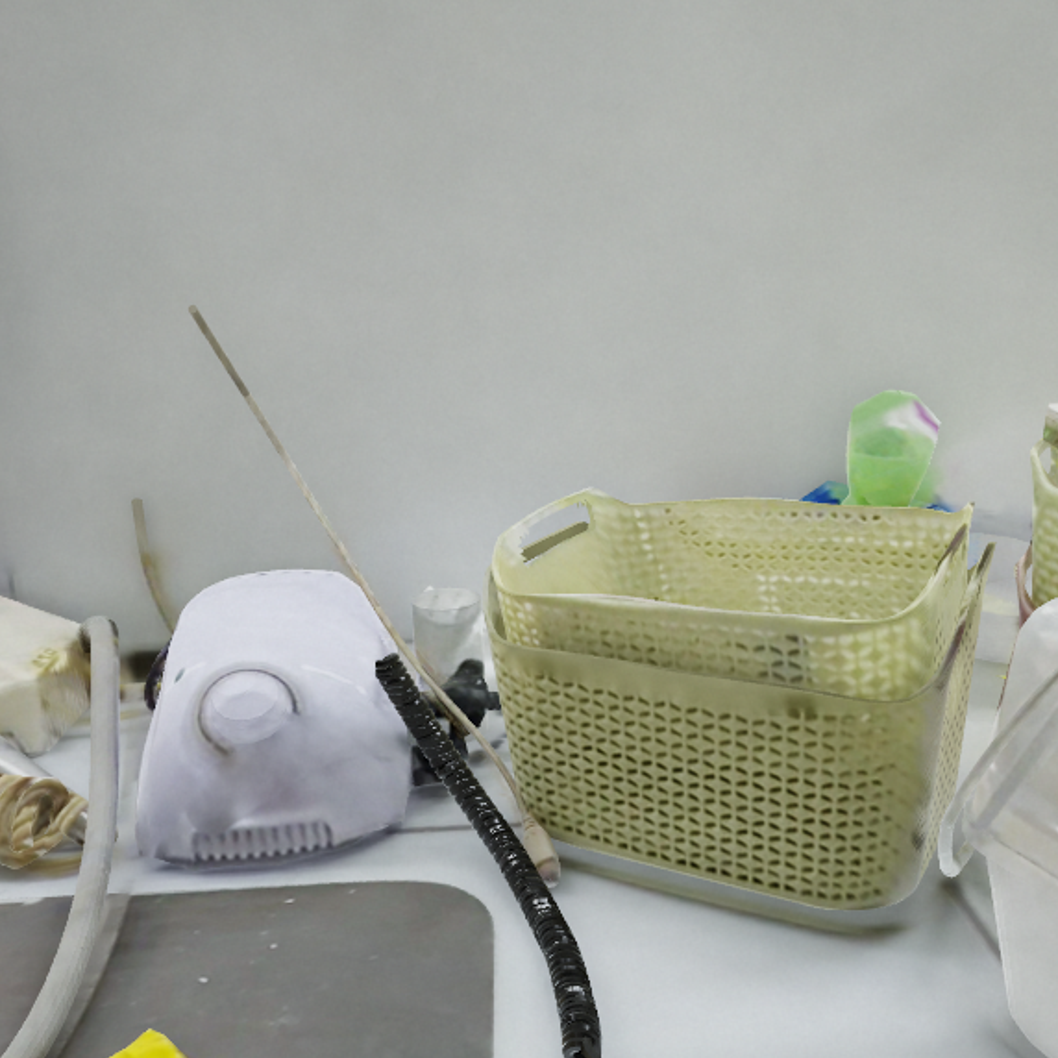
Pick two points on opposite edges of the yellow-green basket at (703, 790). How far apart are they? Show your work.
Actual span ≈ 15.6 cm
Opposite edges: (508, 744), (965, 724)
Span in pixels = sqrt((965 - 508)^2 + (744 - 724)^2) = 457 px
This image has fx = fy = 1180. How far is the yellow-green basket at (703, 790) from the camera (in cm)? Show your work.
Distance = focal length * actual span / span in pixels = 1180 * 15.6 / 457 = 40.3 cm
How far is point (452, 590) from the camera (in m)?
0.514
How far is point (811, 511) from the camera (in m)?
0.459
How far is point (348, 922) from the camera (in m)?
0.380
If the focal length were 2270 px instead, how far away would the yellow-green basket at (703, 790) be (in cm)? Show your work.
Distance = focal length * actual span / span in pixels = 2270 * 15.6 / 457 = 77.5 cm
